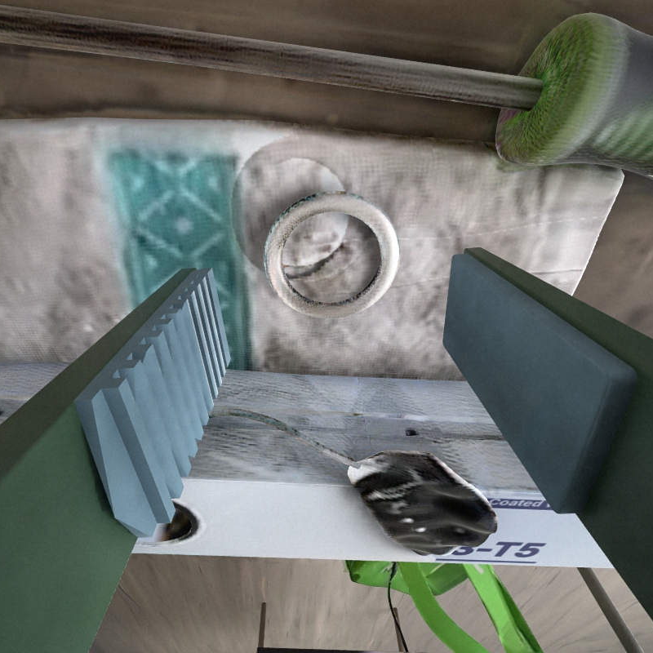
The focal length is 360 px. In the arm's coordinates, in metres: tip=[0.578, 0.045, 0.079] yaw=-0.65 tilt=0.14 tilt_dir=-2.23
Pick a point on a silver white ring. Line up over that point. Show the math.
Silver white ring: at (383, 278)
Going straight down, the gripper lands at: (325, 261)
Offset right in the image ≈ 0.016 m
Offset up in the image ≈ -0.005 m
Image right, in the arm's axes = (cos(yaw), sin(yaw)) = (cos(-0.65), sin(-0.65)) = (0.796, -0.605)
Image up, in the arm's axes = (-sin(yaw), cos(yaw)) = (0.605, 0.796)
Move = offset right × image right + offset up × image up = 0.016 × (0.796, -0.605) + (-0.005) × (0.605, 0.796) = (0.010, -0.014) m
Goal = tip + move = (0.578, 0.045) + (0.010, -0.014) = (0.588, 0.031) m
Length of the move = √(0.010² + (-0.014)²) = 0.017 m
Lined up already (within 0.02 m)? 0.017 < 0.02, so yes
